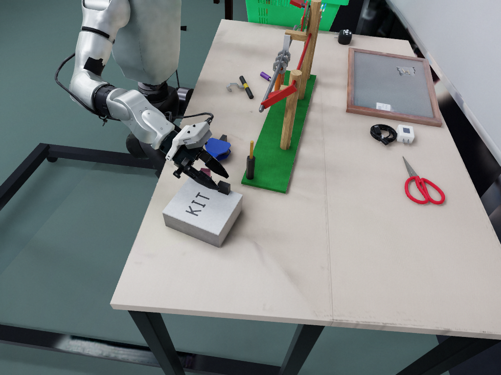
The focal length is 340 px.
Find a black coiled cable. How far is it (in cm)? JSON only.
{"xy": [378, 128], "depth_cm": 93.7}
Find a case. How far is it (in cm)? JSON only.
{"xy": [204, 223], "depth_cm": 66.4}
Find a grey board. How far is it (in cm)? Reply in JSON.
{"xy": [371, 91], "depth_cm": 106.7}
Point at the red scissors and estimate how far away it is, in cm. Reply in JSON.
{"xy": [417, 178], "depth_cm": 82.7}
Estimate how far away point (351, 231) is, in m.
0.73
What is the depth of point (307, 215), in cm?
75.0
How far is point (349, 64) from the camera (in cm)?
116.4
